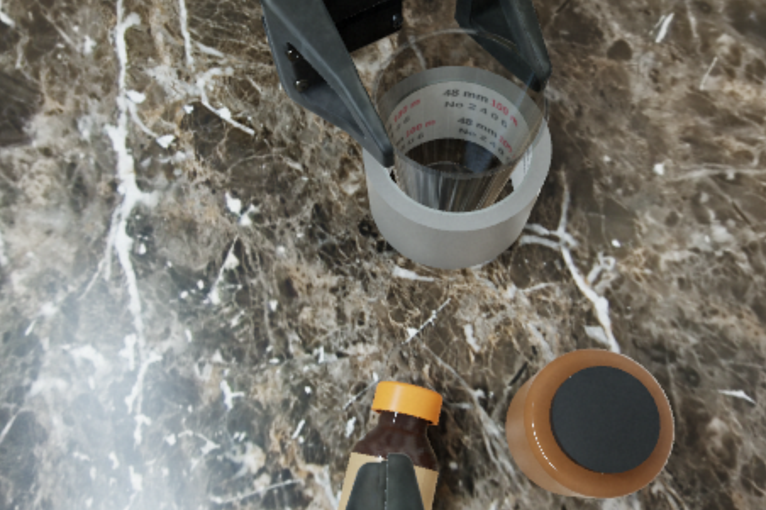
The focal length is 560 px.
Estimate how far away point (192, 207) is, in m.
0.330
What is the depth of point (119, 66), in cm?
35.9
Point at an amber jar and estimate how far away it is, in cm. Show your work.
Position in the image: (527, 434)
Endpoints: (505, 423), (674, 423)
Size in the image = 674 − 505 = 169 px
Actual size ≈ 7.4 cm
Distance from the camera = focal length × actual size ÷ size in the image = 560 × 7.4 ÷ 169 = 24.5 cm
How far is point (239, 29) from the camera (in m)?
0.366
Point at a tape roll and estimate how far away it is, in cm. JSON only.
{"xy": [416, 231], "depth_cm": 27.9}
